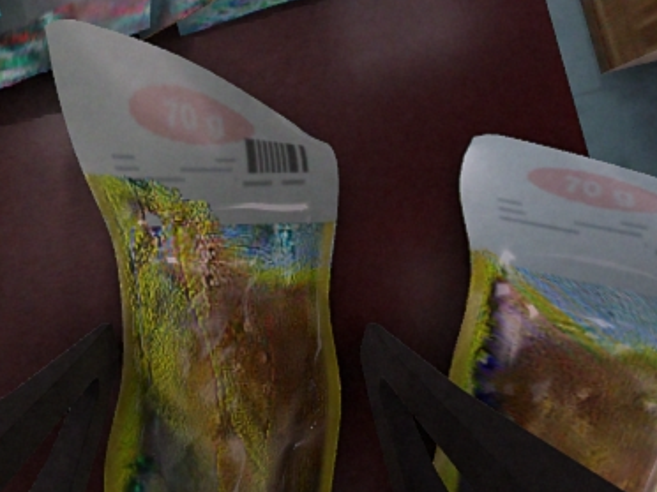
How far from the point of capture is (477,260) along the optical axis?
0.373 feet

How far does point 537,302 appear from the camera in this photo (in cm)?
10.9

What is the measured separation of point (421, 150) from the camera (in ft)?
0.39

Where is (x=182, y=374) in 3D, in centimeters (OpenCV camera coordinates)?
(-4.0, 3.4, 8.6)

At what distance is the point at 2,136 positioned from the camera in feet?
0.28

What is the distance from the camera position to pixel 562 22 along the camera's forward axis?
1.03 m

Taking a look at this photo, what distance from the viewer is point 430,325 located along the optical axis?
12.3cm

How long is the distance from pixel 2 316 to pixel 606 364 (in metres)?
0.17

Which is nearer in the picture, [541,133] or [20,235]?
[20,235]

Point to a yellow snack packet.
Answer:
(264, 420)

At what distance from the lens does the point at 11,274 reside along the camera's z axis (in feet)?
0.29

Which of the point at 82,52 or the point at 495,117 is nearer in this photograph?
the point at 82,52

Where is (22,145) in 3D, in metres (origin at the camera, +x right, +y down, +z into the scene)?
(-0.099, -0.032, 0.086)

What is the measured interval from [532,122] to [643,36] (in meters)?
1.12

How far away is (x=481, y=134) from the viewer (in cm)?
12.4

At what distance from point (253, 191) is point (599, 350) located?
0.311 feet

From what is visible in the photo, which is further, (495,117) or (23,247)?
(495,117)

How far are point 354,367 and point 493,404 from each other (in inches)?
1.46
